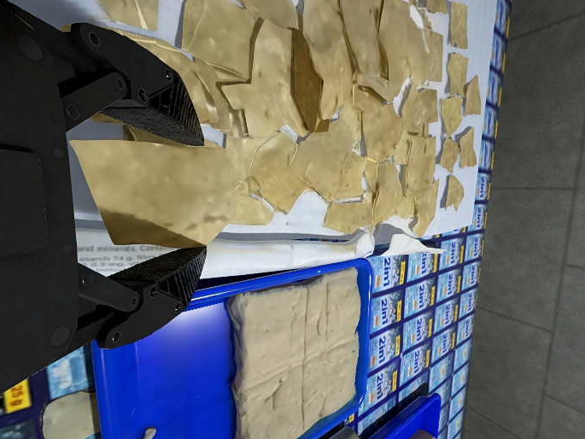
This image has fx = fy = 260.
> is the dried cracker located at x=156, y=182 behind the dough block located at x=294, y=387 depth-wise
No
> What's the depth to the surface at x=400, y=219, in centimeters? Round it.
46
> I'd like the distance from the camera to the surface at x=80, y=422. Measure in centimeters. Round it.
23
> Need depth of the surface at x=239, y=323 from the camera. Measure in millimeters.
277
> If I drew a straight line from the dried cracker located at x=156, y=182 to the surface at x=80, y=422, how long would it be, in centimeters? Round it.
23
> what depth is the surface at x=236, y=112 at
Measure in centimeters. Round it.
27
